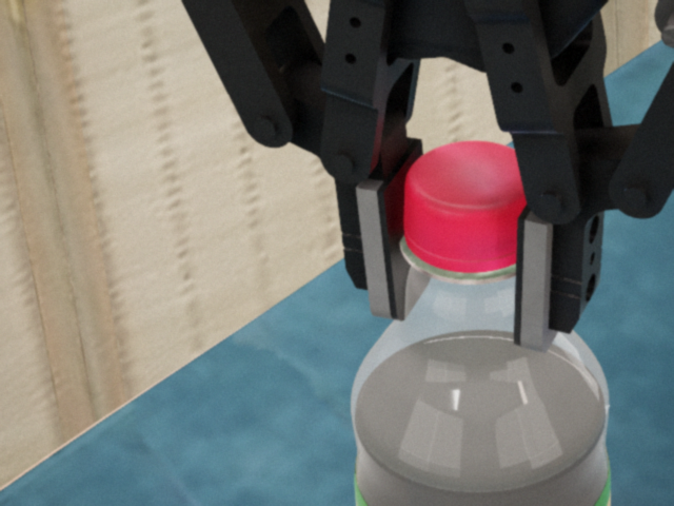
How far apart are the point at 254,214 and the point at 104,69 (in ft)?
0.645

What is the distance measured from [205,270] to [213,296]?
2.6 centimetres

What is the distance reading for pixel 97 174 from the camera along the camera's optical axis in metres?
1.551

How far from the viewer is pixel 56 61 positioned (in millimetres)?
1481

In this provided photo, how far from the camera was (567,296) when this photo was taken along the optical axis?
482mm

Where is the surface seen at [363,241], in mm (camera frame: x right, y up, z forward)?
(6, 2, 492)

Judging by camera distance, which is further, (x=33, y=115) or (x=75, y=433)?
(x=75, y=433)

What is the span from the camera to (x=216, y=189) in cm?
162.0

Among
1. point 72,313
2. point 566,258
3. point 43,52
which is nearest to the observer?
point 566,258

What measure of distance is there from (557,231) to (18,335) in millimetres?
1140

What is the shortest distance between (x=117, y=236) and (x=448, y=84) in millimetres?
288

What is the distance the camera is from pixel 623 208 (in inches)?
17.94

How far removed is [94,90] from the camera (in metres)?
1.514

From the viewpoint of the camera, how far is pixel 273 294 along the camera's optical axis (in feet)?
5.584

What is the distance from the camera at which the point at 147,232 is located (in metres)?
1.603

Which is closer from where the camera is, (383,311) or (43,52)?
(383,311)

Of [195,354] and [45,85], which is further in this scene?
[195,354]

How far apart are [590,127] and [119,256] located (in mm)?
1146

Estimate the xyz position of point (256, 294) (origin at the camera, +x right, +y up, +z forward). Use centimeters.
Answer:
(-6.1, -3.2, 169.2)

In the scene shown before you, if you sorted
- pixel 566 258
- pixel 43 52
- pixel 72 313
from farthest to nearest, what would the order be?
pixel 72 313 > pixel 43 52 > pixel 566 258

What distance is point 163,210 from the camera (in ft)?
5.253

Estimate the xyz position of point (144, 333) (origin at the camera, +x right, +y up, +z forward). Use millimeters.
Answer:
(-143, -60, 1648)

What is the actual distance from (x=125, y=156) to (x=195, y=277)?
13.4 cm
